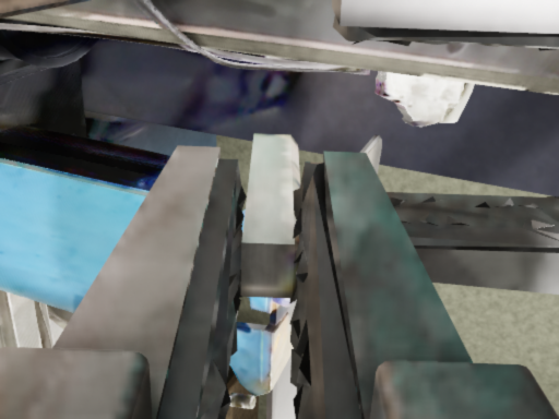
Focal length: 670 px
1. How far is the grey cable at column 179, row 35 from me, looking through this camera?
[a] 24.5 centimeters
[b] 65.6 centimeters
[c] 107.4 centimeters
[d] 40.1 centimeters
b
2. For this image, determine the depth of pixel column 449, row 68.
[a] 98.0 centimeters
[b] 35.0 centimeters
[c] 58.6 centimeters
c
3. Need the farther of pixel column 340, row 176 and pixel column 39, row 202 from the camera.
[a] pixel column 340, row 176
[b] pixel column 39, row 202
b
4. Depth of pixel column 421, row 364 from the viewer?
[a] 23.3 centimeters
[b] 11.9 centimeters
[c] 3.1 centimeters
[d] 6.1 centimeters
c
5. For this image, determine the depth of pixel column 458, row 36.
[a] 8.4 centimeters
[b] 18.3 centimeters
a
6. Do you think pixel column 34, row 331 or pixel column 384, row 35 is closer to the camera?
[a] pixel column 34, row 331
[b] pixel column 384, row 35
b
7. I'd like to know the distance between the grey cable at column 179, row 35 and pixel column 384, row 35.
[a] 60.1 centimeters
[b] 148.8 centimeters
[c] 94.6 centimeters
a
